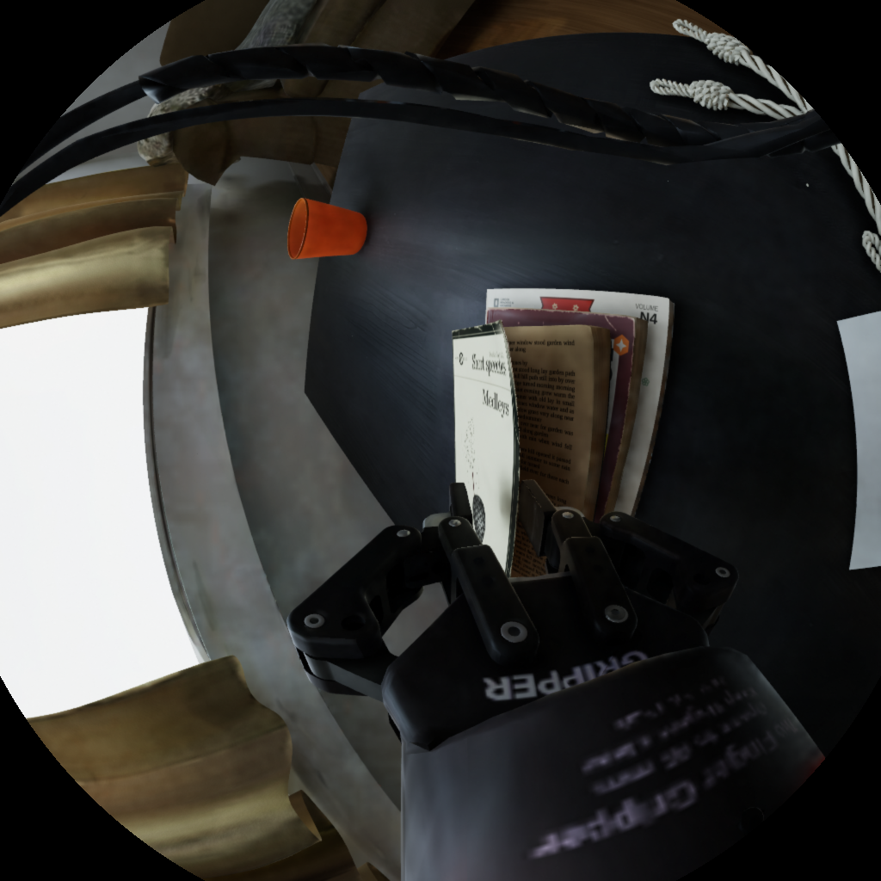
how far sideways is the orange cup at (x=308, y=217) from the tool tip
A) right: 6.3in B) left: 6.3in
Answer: B) left: 6.3in
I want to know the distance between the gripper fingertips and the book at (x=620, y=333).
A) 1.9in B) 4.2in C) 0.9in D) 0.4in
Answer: B) 4.2in
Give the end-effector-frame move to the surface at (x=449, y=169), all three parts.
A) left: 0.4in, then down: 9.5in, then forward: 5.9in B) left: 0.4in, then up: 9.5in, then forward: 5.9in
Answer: B) left: 0.4in, then up: 9.5in, then forward: 5.9in
